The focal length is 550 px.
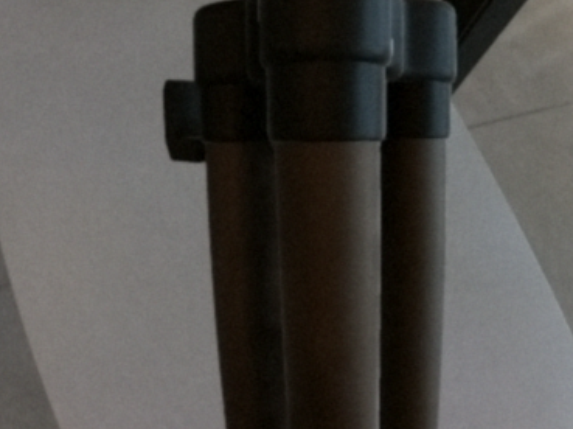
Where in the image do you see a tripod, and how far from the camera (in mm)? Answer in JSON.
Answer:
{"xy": [325, 292], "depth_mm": 93}

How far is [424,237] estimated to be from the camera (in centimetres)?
12.6

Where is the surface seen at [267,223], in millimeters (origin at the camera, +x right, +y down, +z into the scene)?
(-4, 2, 130)

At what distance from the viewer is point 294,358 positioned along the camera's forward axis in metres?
0.098

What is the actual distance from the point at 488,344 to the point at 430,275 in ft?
1.075

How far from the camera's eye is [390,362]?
0.439 ft

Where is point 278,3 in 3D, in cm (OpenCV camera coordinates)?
(-0.2, -3.5, 8.7)

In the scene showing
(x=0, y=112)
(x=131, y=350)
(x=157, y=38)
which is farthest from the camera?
(x=157, y=38)

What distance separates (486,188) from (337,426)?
42.1 centimetres

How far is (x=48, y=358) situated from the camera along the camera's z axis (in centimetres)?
35.6

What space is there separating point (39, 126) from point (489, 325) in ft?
1.345

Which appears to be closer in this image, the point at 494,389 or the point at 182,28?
the point at 494,389

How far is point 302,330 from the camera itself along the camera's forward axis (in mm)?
96

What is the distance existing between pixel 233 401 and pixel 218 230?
0.046m

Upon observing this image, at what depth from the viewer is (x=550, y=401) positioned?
1.327 feet

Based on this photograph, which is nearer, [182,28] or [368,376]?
[368,376]

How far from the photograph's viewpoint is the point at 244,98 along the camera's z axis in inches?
4.81

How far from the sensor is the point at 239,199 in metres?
0.127
